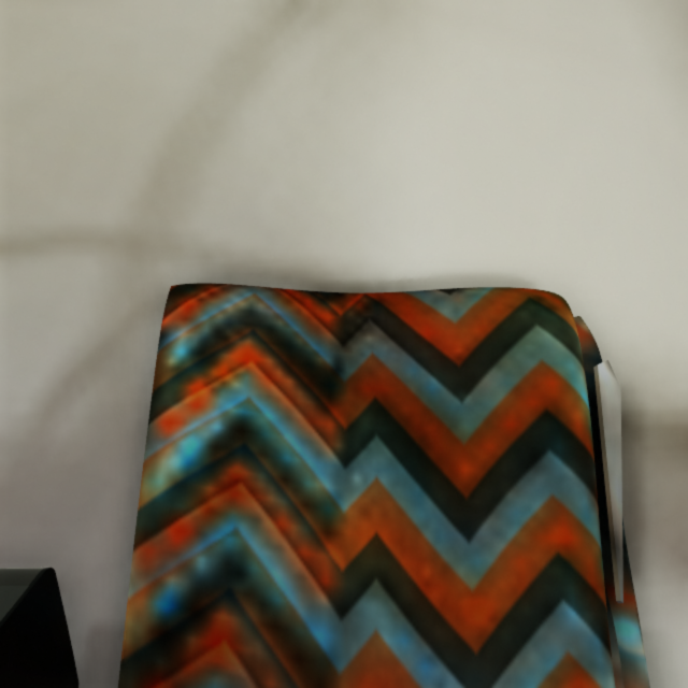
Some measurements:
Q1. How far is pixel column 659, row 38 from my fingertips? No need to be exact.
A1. 6 inches.

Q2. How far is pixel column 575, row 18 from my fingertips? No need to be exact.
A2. 5 inches.

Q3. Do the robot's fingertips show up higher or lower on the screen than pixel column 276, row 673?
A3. Higher.

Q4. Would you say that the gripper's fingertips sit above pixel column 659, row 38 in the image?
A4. No.

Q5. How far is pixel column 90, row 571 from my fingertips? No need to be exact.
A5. 2 inches.

